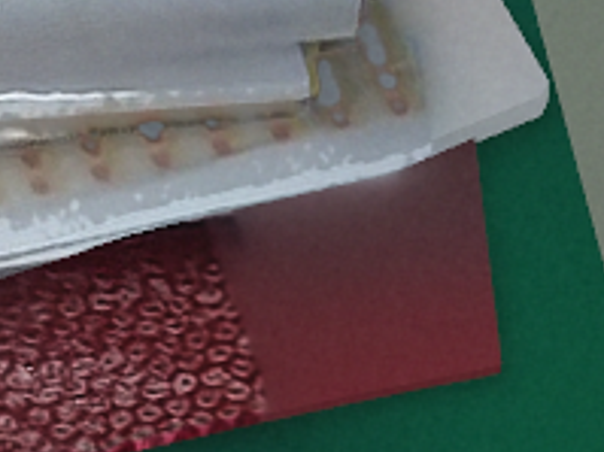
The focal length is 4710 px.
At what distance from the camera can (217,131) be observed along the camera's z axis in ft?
6.09

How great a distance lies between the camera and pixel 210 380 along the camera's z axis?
5.873 feet

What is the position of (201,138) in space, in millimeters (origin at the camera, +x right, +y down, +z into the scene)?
(-39, -35, 1855)

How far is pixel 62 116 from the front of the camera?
1.86 meters

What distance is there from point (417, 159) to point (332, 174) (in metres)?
0.04

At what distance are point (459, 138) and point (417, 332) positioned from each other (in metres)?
0.10

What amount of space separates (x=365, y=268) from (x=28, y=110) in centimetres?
14.5

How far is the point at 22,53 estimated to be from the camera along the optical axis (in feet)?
6.07

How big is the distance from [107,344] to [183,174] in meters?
0.08

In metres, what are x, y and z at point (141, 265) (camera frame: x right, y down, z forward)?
(-0.062, 0.015, 1.832)

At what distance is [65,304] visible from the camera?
5.961ft

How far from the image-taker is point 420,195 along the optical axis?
6.098 ft

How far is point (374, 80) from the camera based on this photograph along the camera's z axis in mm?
1877

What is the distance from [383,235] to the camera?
184.4 centimetres

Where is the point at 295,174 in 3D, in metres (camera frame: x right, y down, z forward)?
(-0.002, -0.020, 1.852)

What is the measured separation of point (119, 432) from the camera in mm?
1772
